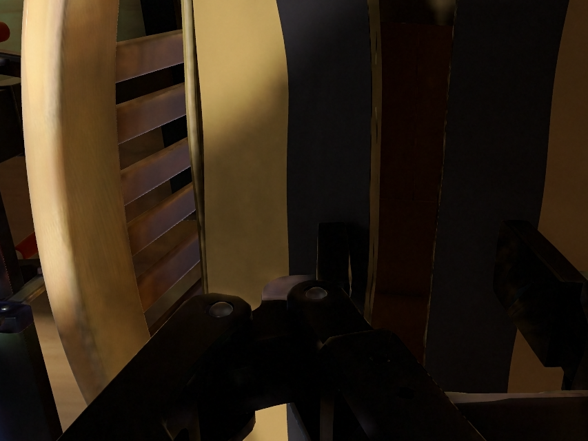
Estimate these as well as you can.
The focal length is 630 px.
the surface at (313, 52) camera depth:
0.160 m
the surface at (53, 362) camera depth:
1.591 m
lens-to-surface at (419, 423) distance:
0.082 m
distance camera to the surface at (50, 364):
1.594 m
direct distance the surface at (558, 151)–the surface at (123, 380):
0.158 m
